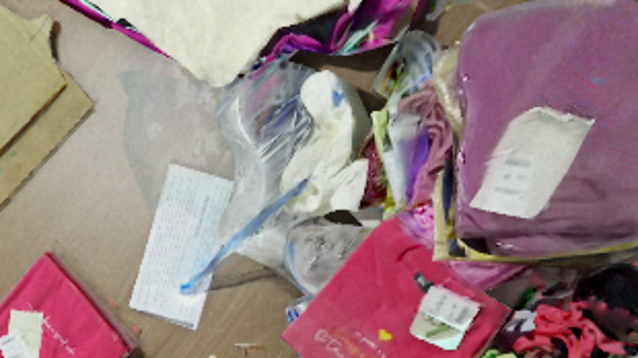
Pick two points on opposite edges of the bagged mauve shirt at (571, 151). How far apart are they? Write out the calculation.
Real span ≈ 26.9 cm
Endpoints: (536, 0), (595, 250)
Span in the image = √((595 − 536)² + (250 − 0)²) = 257 px
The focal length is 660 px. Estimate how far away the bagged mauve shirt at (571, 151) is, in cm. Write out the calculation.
Depth = focal length × real span ÷ span in the image = 660 × 26.9 ÷ 257 = 69.1 cm
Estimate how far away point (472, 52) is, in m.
0.713
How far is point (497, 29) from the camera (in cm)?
70.8
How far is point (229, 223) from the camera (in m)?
0.863
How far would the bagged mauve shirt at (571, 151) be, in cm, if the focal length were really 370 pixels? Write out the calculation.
Depth = focal length × real span ÷ span in the image = 370 × 26.9 ÷ 257 = 38.7 cm
